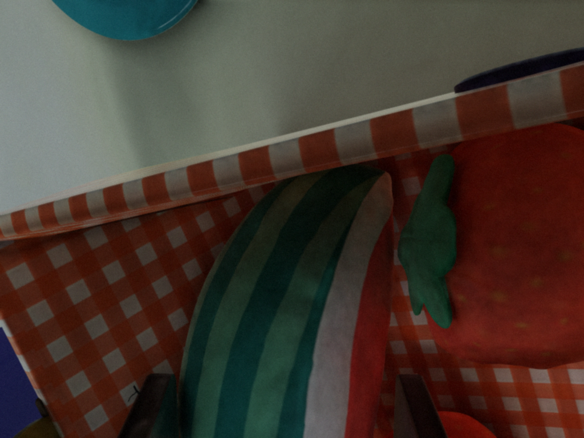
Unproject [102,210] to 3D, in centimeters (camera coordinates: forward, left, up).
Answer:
(10.5, 3.2, 0.2)

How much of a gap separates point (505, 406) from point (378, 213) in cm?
8.4

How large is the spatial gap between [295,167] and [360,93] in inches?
4.28

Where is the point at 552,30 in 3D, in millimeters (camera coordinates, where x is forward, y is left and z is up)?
(147, -62, 45)

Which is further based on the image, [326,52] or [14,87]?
[14,87]

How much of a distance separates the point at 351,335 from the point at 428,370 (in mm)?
71

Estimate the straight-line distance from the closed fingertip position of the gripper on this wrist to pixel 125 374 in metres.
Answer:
0.043

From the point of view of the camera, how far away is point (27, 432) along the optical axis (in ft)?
0.481

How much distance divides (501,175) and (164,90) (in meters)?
0.140

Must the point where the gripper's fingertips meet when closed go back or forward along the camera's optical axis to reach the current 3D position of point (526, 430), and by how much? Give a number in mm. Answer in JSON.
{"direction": "forward", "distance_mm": 29}

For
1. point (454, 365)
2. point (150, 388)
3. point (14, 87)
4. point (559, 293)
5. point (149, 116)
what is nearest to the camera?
point (559, 293)

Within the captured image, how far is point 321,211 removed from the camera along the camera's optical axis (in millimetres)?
146

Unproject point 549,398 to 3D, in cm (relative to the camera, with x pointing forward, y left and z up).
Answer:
(18.0, -7.6, -5.3)

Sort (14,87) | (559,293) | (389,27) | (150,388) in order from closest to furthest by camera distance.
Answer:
1. (559,293)
2. (150,388)
3. (389,27)
4. (14,87)

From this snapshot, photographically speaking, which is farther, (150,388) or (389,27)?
(389,27)

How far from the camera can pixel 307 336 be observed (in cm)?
13.7

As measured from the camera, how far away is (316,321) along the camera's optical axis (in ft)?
0.450

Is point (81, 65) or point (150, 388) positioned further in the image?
point (81, 65)

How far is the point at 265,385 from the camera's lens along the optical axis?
0.453 feet

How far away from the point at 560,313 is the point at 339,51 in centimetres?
9.9

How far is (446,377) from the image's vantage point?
19.7cm

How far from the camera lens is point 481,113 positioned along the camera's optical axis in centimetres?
6.4

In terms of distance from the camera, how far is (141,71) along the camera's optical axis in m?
0.225

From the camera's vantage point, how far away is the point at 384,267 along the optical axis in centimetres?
14.7

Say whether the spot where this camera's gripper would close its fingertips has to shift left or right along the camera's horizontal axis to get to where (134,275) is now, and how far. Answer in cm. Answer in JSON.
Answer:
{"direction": "left", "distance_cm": 4.1}

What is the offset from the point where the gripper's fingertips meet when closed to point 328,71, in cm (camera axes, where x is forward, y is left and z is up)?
(2.4, -1.3, 9.1)

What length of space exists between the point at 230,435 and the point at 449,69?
108 mm
